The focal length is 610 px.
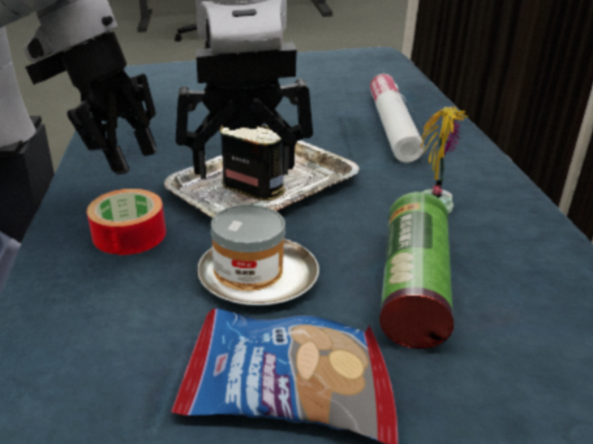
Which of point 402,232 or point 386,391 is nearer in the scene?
point 386,391

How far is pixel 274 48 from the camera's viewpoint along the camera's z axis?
557 millimetres

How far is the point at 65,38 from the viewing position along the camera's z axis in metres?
0.693

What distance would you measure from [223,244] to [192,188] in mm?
265

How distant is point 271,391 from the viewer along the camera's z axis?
0.547 metres

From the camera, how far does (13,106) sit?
3.412 feet

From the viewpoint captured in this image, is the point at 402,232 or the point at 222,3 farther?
the point at 402,232

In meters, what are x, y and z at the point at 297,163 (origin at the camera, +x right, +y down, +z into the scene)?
(-0.006, -0.092, 1.001)

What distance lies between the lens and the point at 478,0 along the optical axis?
5.444 feet

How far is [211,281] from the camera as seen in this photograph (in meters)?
0.723

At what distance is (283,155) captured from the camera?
0.694 metres

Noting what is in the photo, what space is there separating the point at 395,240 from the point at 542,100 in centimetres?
105.6

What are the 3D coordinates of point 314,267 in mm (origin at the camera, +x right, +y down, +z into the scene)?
(15, 54, 745)

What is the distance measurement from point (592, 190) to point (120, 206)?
0.945 metres

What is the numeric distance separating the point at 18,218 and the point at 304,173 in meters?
0.564

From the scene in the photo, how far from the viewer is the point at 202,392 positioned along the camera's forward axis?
0.559 metres
